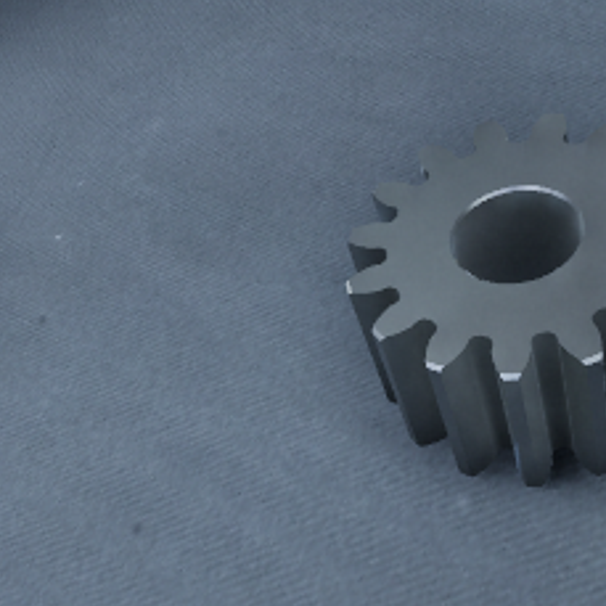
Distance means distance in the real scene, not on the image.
Please determine how far apart the point at (435, 22) and the point at (403, 345) are.
=> about 9.4 centimetres
Tell me the distance from the viewpoint to the point at (422, 472).
=> about 14.4 centimetres
What's the z-distance of the point at (387, 435) from the camera?
=> about 14.9 centimetres
